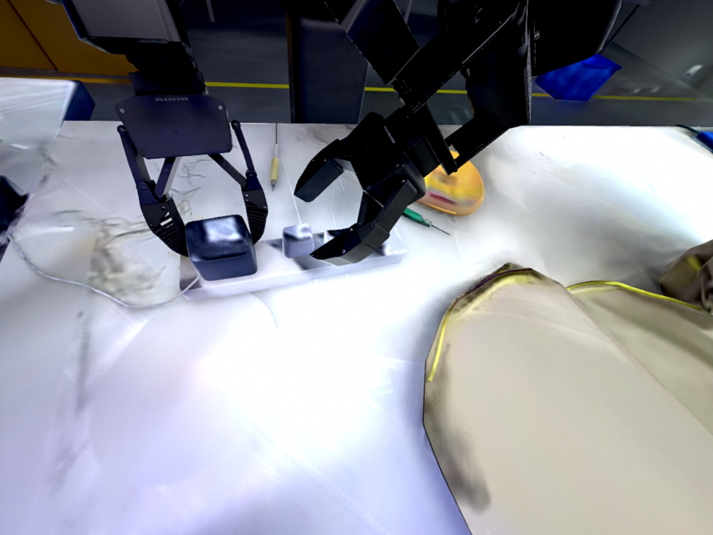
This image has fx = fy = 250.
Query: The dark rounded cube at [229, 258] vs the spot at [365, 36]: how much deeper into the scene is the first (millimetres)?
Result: 125 millimeters
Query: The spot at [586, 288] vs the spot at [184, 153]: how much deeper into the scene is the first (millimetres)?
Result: 184 millimeters
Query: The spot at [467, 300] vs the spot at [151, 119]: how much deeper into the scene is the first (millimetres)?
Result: 93 millimeters
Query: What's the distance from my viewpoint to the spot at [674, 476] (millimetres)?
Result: 213 millimeters
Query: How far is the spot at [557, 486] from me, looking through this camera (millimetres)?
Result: 196 millimeters
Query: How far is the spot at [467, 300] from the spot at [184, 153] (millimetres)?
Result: 331 millimeters
